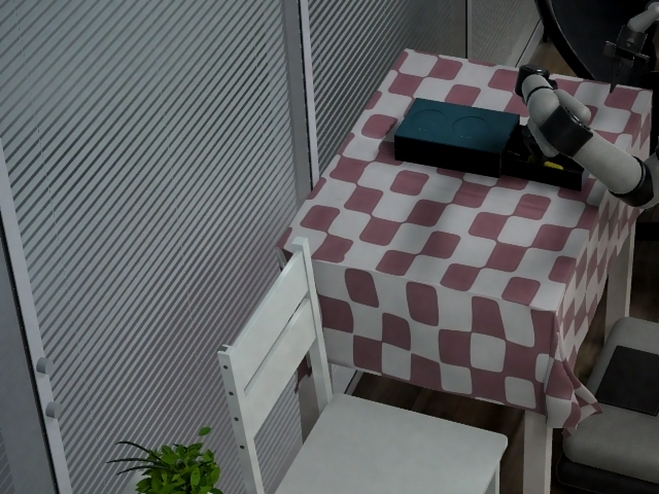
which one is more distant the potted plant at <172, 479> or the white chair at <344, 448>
The white chair
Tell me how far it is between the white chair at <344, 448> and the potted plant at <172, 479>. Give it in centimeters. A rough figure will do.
Roughly 77 centimeters
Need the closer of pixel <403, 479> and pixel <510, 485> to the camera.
Pixel <403, 479>
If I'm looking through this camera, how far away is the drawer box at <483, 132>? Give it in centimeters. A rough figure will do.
Roughly 376 centimeters
